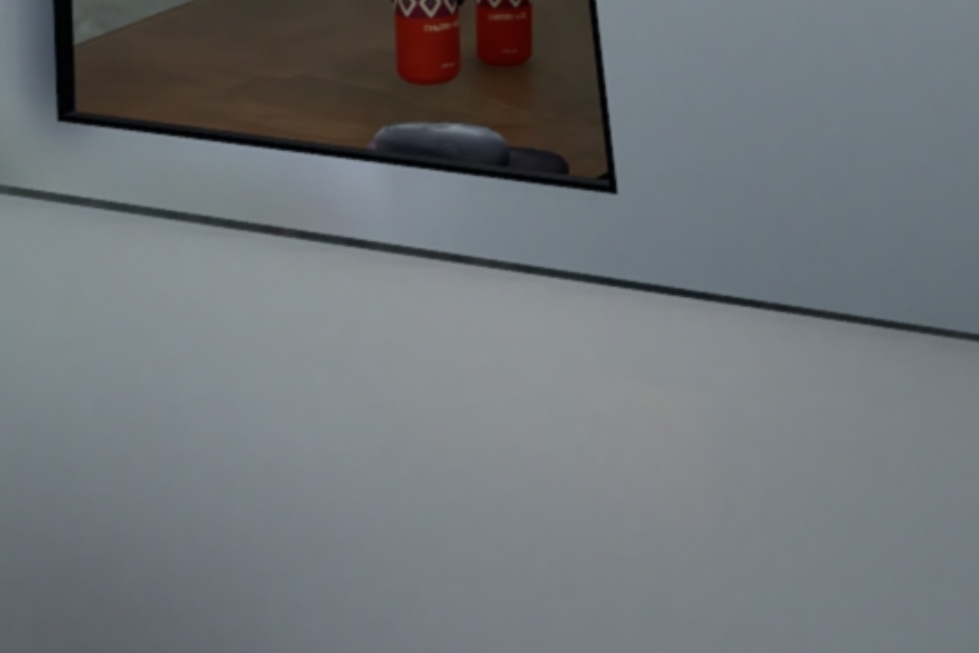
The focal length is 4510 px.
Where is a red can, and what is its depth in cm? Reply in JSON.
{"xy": [428, 2], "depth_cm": 445.9}
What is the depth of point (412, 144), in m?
4.02
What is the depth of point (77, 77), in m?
5.14
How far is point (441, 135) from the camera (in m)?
4.02
